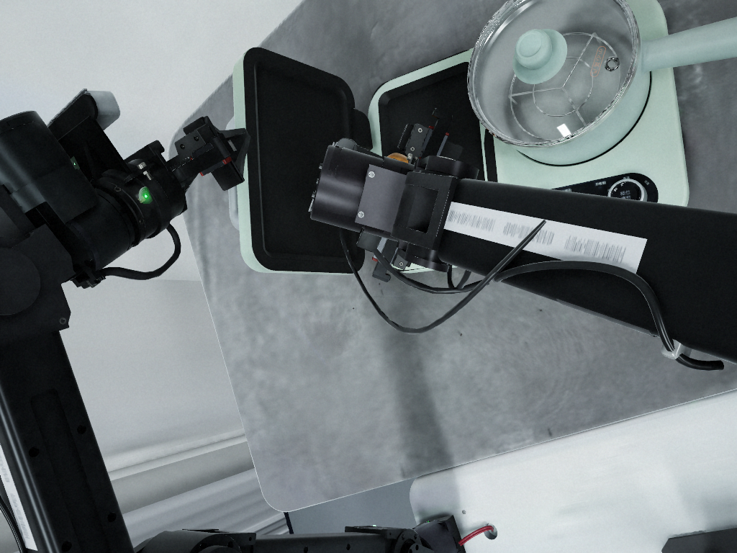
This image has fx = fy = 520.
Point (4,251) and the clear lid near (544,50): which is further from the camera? clear lid near (544,50)
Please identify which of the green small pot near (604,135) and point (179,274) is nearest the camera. green small pot near (604,135)
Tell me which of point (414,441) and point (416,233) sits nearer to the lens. point (416,233)
